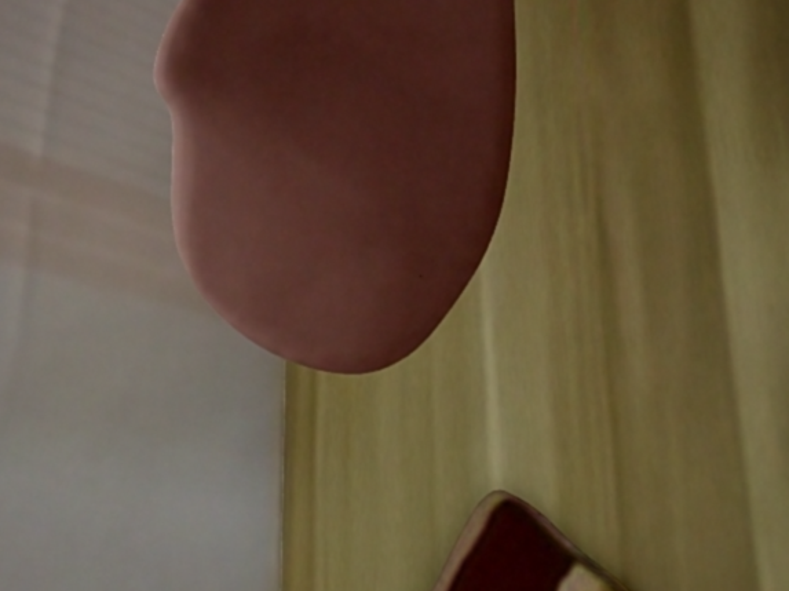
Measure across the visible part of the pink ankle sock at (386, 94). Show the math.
Physical size ≈ 6.0 cm
Endpoints: (159, 93), (516, 96)
Apparent size = √((516 - 159)² + (96 - 93)²) = 357 px
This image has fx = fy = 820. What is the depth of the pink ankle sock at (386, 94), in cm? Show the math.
Depth = focal length × physical size / apparent size = 820 × 6.0 / 357 = 13.8 cm
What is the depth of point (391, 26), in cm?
13.2
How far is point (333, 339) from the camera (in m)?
0.14
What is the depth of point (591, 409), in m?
0.26
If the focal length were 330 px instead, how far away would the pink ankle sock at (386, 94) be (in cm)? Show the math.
Depth = focal length × physical size / apparent size = 330 × 6.0 / 357 = 5.5 cm
